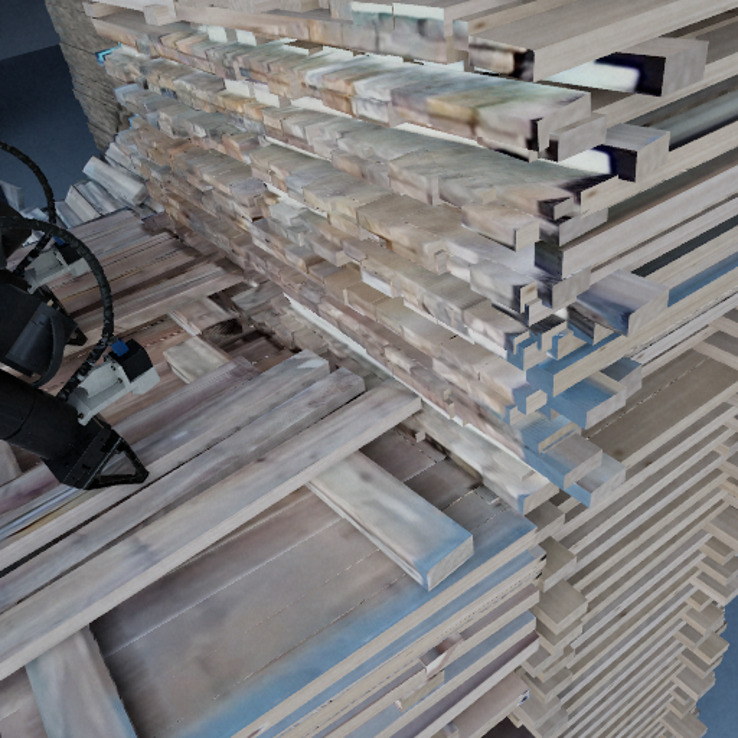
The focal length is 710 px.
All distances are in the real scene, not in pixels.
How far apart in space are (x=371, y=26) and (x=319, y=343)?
0.453m

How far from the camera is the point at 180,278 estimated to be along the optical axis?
1.100m

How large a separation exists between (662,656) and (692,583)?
15.8 cm

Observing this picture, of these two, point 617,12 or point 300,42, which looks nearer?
point 617,12

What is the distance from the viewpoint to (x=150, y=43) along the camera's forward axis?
101.3 cm

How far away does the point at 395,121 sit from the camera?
622 mm

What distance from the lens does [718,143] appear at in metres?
0.586

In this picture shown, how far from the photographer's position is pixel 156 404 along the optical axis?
85.8 centimetres

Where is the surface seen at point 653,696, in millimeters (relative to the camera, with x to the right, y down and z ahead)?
(515, 593, 1307)

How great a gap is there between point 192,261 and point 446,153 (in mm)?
635

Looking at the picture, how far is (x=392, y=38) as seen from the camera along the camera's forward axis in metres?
0.563

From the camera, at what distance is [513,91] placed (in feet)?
1.774

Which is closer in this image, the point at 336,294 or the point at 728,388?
the point at 336,294

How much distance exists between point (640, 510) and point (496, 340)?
442 millimetres

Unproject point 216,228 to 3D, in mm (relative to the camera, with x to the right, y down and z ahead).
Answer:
(-247, -228, 1149)

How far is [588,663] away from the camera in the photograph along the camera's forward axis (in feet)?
3.415

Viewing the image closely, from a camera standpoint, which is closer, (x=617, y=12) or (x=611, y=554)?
(x=617, y=12)
